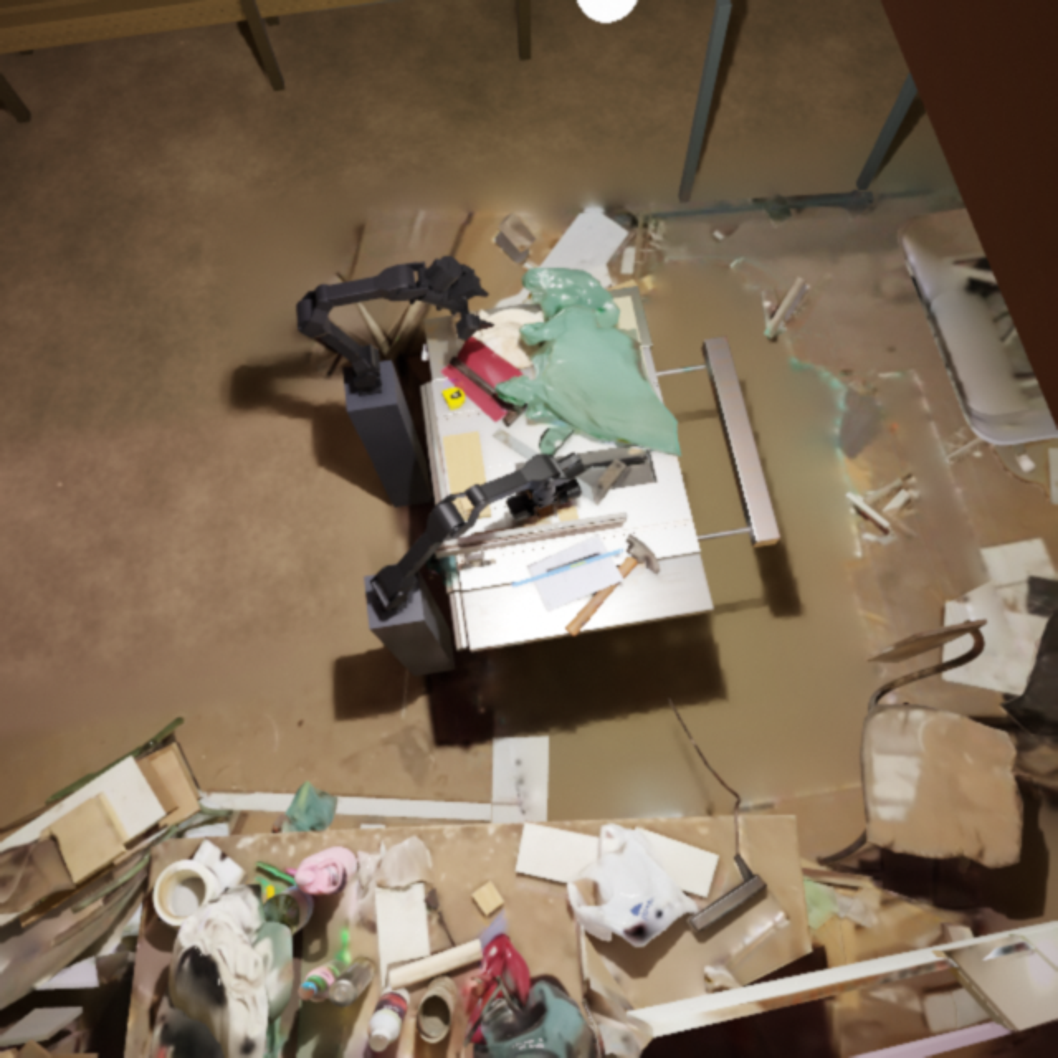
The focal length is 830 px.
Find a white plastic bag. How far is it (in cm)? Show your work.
Location: (627, 890)
Edge pixels: (582, 922), (658, 862)
Span in pixels = √((658 - 582)² + (922 - 862)²) = 97 px
Physical span ≈ 20.9 cm
Depth = focal length · physical span / span in pixels = 830 · 20.9 / 97 = 178.8 cm
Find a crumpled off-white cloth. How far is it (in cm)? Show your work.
Location: (204, 943)
Edge pixels: (168, 975), (264, 975)
Span in pixels = 264 - 168 = 96 px
Physical span ≈ 20.2 cm
Depth = focal length · physical span / span in pixels = 830 · 20.2 / 96 = 174.6 cm
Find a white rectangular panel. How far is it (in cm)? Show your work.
Location: (404, 919)
Edge pixels: (378, 936), (427, 932)
Span in pixels = √((427 - 378)² + (936 - 932)²) = 49 px
Physical span ≈ 11.1 cm
Depth = focal length · physical span / span in pixels = 830 · 11.1 / 49 = 188.0 cm
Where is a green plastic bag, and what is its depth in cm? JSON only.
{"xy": [604, 329], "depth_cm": 211.4}
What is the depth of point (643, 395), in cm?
217.8
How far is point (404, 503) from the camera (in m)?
2.986
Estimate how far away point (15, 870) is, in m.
2.232
